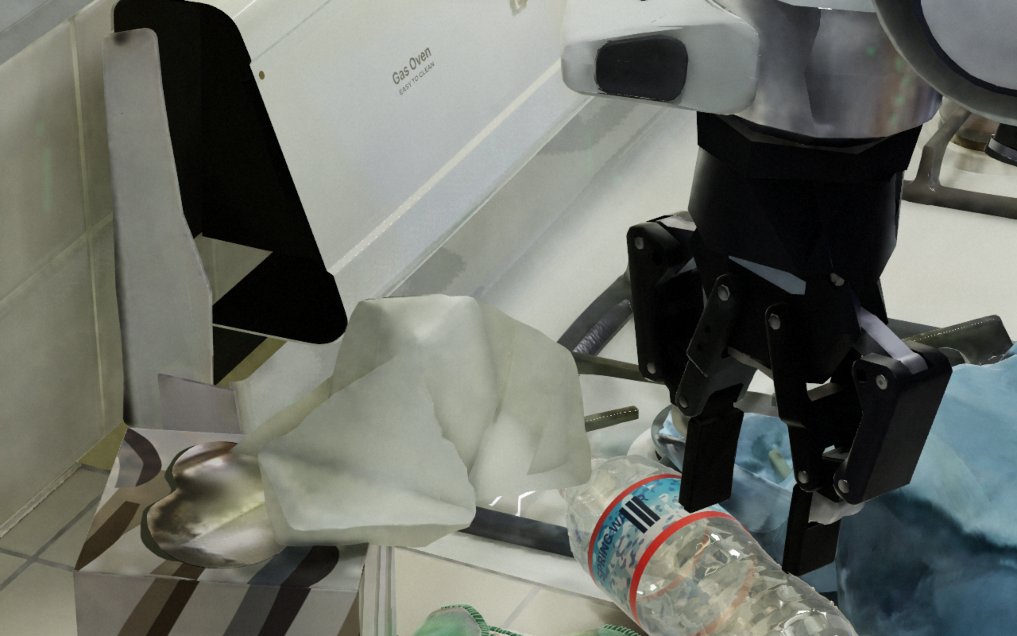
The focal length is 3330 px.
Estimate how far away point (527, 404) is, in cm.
131.1
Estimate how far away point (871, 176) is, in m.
1.12
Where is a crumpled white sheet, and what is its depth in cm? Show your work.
Pixel: (401, 416)
Opposite edges: (261, 475), (571, 353)
Size in pixels = sqrt((571 - 261)^2 + (475 - 353)^2) = 333 px
Physical size: about 12.9 cm
Distance = focal length * physical size / size in pixels = 3330 * 12.9 / 333 = 129.0 cm
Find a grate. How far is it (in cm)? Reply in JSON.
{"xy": [941, 195], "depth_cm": 185.3}
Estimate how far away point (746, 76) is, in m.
1.09
